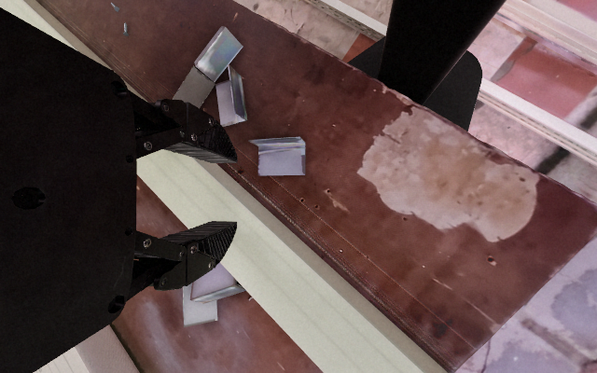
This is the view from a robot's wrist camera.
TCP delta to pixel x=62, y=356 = 0.248 metres left, then 0.217 metres down, then 0.047 metres forward
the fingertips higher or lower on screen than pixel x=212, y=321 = higher
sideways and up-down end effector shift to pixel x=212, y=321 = 0.044 metres left, then 0.160 metres down
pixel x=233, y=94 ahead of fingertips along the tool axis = 0.030 metres
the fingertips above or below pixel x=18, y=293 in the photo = above
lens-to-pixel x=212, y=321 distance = 0.248 metres
